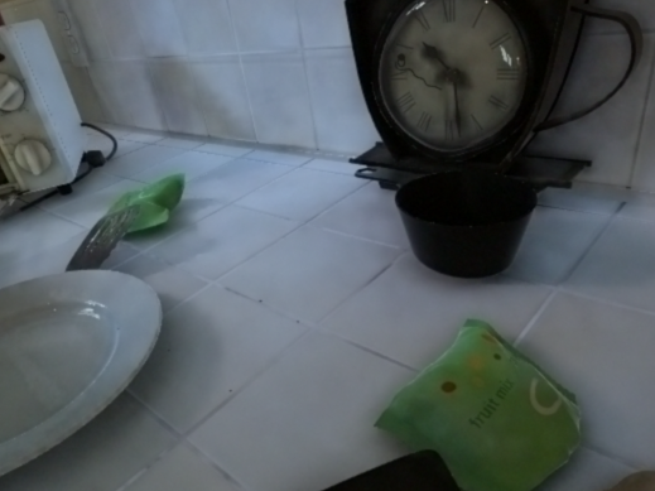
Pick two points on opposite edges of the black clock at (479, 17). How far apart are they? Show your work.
Actual size ≈ 20.9 cm
Endpoints: (347, 22), (628, 13)
Size in the image = √((628 − 347)² + (22 − 13)²) = 281 px
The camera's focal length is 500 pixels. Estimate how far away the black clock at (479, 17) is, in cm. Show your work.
Distance = focal length × actual size ÷ size in the image = 500 × 20.9 ÷ 281 = 37.2 cm
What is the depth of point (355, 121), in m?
0.553
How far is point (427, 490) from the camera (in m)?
0.170
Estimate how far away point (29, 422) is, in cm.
28.8
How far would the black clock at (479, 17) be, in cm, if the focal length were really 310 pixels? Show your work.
Distance = focal length × actual size ÷ size in the image = 310 × 20.9 ÷ 281 = 23.1 cm
